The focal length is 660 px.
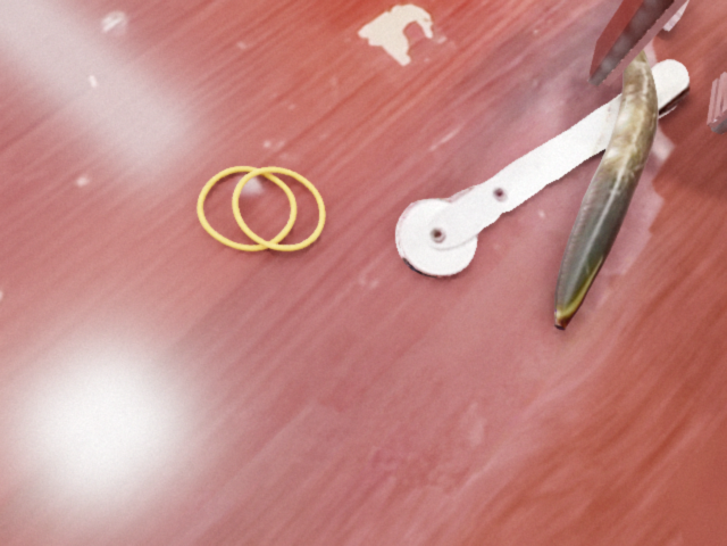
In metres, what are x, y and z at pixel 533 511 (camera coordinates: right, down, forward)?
(0.057, 0.080, 0.222)

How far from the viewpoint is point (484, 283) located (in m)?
0.244

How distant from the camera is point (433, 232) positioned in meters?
0.244

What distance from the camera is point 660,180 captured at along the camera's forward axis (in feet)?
0.894

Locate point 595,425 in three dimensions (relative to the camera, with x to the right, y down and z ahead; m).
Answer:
(0.082, 0.054, 0.235)

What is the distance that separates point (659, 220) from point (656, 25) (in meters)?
0.089

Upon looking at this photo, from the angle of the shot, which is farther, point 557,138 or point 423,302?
point 557,138

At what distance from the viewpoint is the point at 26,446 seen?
20.1 cm

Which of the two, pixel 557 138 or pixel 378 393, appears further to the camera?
pixel 557 138

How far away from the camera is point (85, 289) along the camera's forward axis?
8.62 inches

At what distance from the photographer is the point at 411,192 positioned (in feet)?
0.824

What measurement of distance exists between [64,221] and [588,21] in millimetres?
232

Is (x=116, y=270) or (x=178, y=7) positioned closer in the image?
(x=116, y=270)

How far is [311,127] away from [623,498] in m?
0.174

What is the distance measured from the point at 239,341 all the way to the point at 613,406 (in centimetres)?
13.5

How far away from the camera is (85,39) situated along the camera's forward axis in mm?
248

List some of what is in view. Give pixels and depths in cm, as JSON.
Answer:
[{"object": "rubber band", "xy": [252, 234], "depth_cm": 22.8}, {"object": "dark curved tapered handle", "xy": [610, 196], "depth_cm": 24.7}]

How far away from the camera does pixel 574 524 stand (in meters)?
0.222
